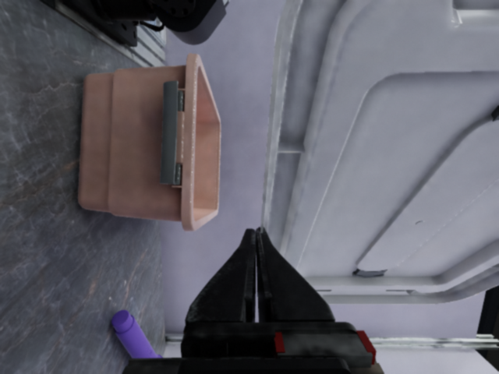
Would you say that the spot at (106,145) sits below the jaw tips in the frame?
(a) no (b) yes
a
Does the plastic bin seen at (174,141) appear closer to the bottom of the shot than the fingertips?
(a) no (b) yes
a
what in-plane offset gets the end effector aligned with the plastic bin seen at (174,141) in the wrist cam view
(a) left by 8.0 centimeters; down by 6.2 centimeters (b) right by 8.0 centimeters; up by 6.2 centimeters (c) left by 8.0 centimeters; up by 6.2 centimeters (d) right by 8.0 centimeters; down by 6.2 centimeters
c
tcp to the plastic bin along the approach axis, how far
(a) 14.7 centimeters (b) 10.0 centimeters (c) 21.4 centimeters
b
